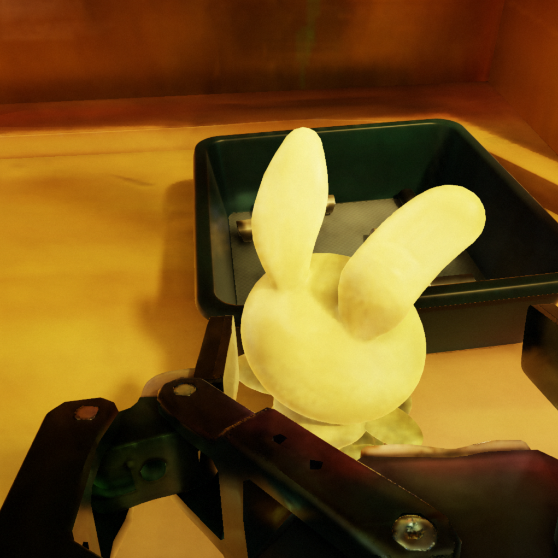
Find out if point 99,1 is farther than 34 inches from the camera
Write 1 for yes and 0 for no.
0
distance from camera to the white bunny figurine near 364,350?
5.9 inches.
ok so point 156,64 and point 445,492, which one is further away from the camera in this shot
Point 156,64.
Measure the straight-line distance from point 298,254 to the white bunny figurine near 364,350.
1.3 inches.
